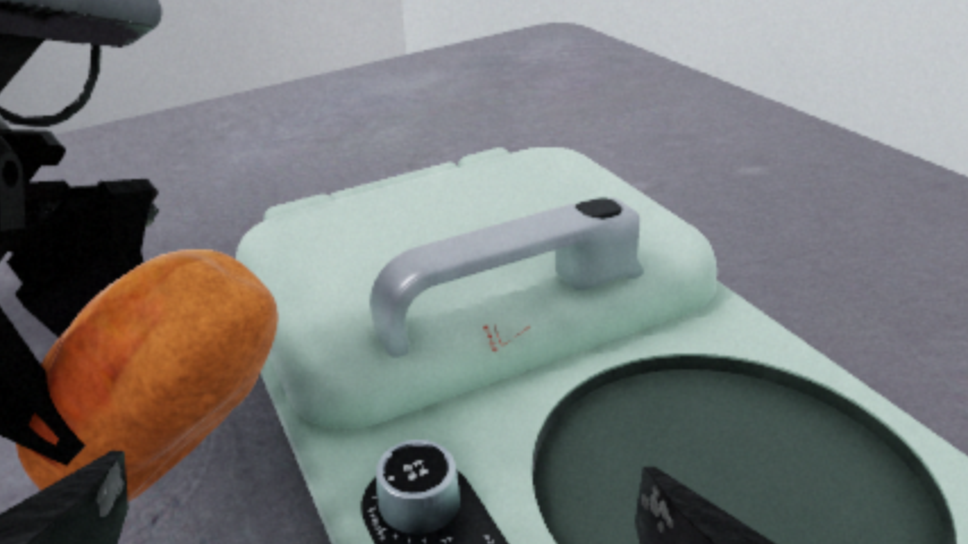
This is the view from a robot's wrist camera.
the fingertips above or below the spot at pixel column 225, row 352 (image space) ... Below.
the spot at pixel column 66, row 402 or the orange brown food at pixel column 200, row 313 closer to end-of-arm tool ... The orange brown food.
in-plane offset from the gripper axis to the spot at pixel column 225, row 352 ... 1.7 inches left, then 0.9 inches down.
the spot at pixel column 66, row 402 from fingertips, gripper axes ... 3.6 inches left, then 1.5 inches down, then 3.9 inches forward.
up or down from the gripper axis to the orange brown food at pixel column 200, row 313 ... Down.
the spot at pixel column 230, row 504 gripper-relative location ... 3.3 inches left, then 7.2 inches down, then 9.9 inches forward.
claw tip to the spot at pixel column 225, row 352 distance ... 4.3 inches.
